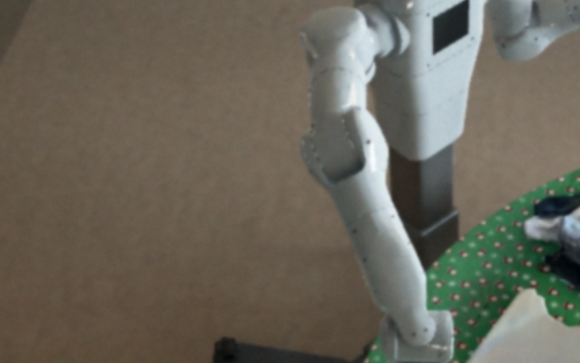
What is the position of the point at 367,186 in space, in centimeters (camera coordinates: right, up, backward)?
(11.6, -0.8, -177.5)

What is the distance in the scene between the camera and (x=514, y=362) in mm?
2084

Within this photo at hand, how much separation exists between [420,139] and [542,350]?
1.537 feet

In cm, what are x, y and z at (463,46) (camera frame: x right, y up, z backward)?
(31.6, 24.5, -218.2)

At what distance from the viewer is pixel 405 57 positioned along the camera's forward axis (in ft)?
6.942

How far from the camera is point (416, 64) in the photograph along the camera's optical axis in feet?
6.978

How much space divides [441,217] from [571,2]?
0.510 m

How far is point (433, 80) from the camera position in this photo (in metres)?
2.183

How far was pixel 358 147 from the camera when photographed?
1.788 meters

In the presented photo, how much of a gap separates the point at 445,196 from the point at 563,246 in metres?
0.326

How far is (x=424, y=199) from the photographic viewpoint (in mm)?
2435

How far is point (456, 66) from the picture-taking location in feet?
7.239

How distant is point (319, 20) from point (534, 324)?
26.28 inches

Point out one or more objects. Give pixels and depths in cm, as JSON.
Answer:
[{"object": "light grey crumpled garment", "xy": [579, 234], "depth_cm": 223.4}]

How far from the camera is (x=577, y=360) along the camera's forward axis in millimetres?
2073
